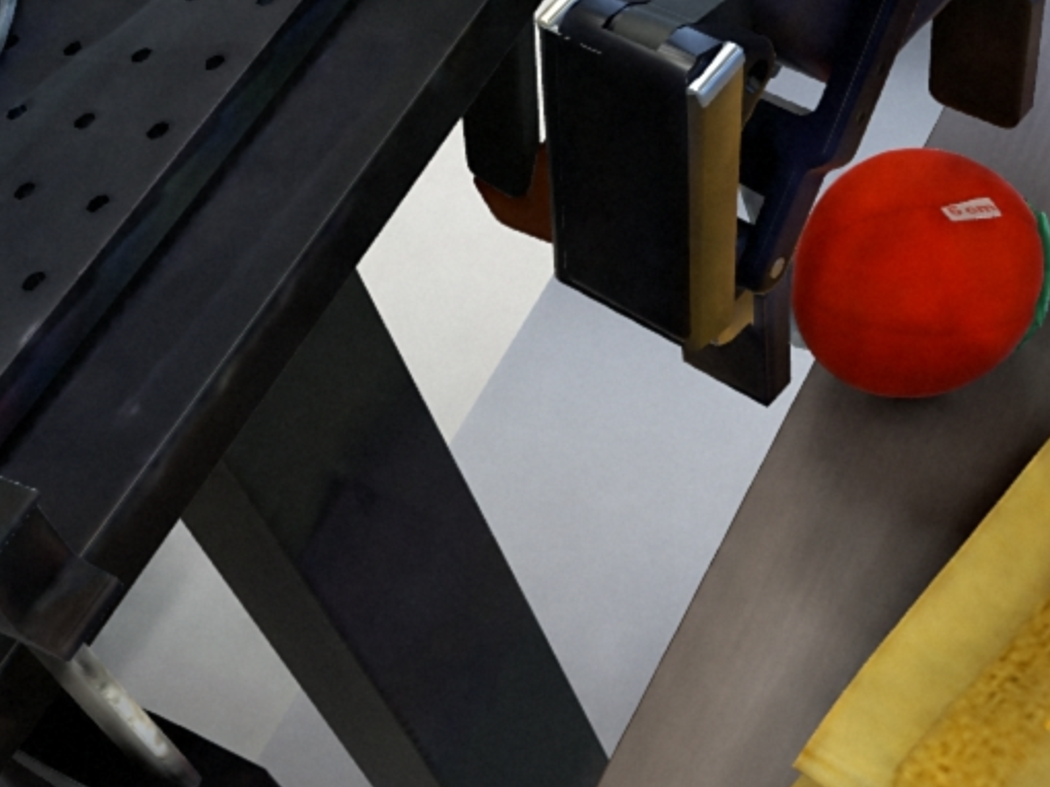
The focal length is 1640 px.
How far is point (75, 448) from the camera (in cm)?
34.3
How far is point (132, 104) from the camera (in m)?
0.405
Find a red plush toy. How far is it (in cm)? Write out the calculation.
Pixel: (939, 248)
Endpoints: (921, 148), (1007, 356)
Apparent size = sqrt((1007 - 921)^2 + (356 - 148)^2) = 225 px
Actual size ≈ 4.6 cm
Depth = focal length * actual size / apparent size = 1640 * 4.6 / 225 = 33.5 cm
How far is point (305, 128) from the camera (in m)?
0.395
